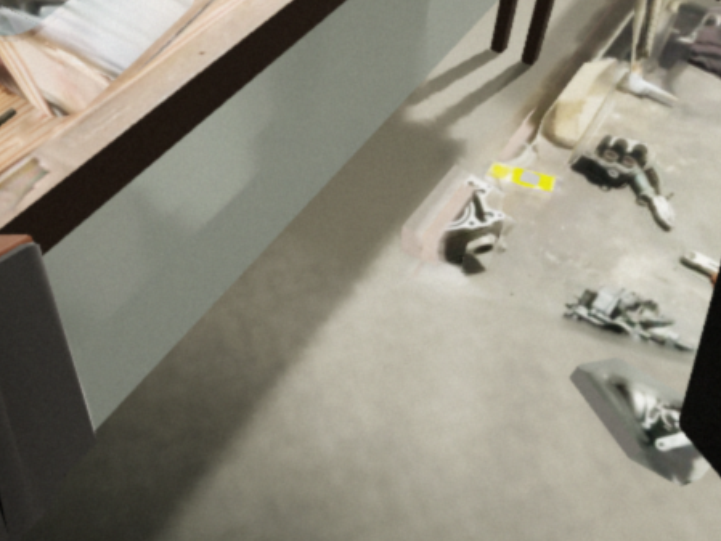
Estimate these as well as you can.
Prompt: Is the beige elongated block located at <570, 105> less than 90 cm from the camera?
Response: No.

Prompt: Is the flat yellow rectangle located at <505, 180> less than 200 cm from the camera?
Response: Yes.

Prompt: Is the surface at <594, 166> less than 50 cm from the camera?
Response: No.

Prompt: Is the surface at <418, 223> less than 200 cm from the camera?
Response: Yes.

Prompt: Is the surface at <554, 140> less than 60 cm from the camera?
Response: No.

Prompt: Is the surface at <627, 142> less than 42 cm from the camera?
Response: No.

